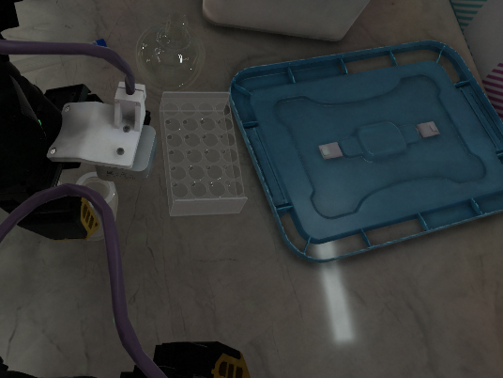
Tell me how wide the clear test tube rack at 205,194 is. Tell me briefly.

Somewhere near 8.0 centimeters.

Confirm or deny: the clear glass flask at 170,56 is wider than 20 centimeters.

nope

How far back from the lens is the clear glass flask at 170,56? Tell me briefly.

I'd say 66.0 centimeters.

Length of the clear test tube rack at 205,194 (longest side)? Tell me briefly.

Around 13.6 centimeters long.

